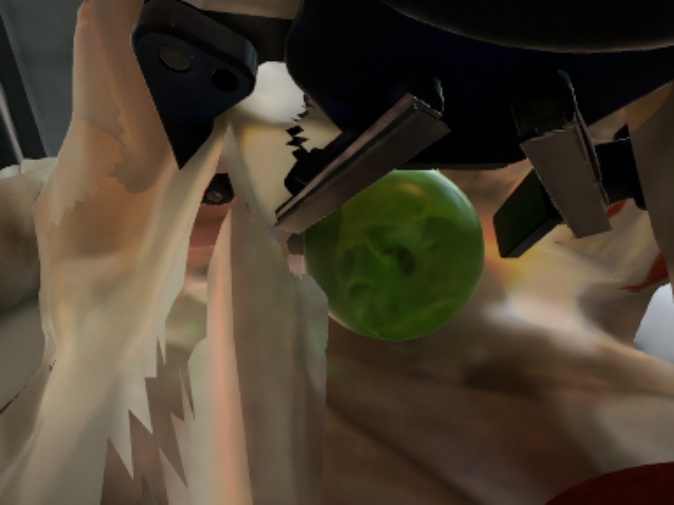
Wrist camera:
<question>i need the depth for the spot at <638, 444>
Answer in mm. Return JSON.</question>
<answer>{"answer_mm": 120}</answer>
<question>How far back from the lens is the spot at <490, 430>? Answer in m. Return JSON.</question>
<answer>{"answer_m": 0.126}</answer>
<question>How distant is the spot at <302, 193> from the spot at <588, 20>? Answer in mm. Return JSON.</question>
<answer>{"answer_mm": 70}</answer>
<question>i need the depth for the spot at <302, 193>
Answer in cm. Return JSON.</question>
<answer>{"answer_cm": 9.9}</answer>
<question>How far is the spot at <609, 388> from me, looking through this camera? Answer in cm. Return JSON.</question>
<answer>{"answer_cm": 14.2}</answer>
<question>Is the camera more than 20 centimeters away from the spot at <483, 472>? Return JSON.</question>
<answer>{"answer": false}</answer>
